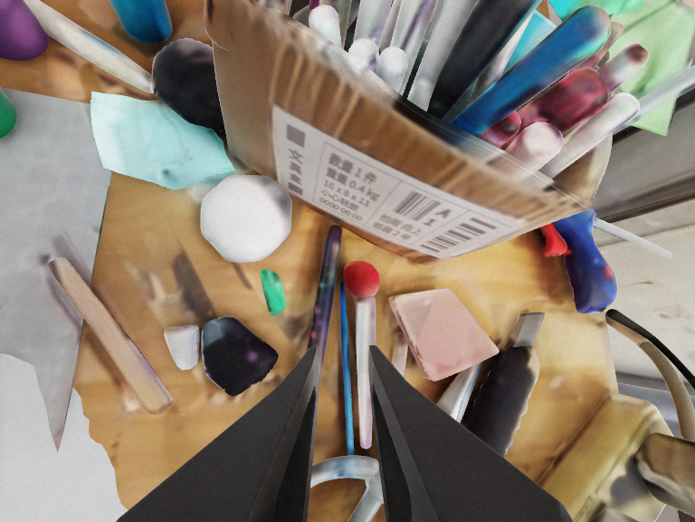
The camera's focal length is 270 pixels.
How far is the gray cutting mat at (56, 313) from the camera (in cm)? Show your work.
Actual size ≈ 19.1 cm
Endpoints: (56, 98), (56, 446)
Apparent size = 446 - 98 = 348 px
Distance = focal length × actual size / apparent size = 270 × 19.1 / 348 = 14.8 cm
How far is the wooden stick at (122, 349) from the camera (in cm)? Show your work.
Actual size ≈ 10.0 cm
Endpoints: (59, 257), (164, 411)
Apparent size = √((164 - 59)² + (411 - 257)²) = 186 px
Distance = focal length × actual size / apparent size = 270 × 10.0 / 186 = 14.5 cm
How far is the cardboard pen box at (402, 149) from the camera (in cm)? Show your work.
Actual size ≈ 16.4 cm
Endpoints: (214, 66), (561, 219)
Apparent size = √((561 - 214)² + (219 - 66)²) = 379 px
Distance = focal length × actual size / apparent size = 270 × 16.4 / 379 = 11.7 cm
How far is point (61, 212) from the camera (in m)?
0.152
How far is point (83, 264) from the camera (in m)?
0.150
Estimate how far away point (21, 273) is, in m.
0.142
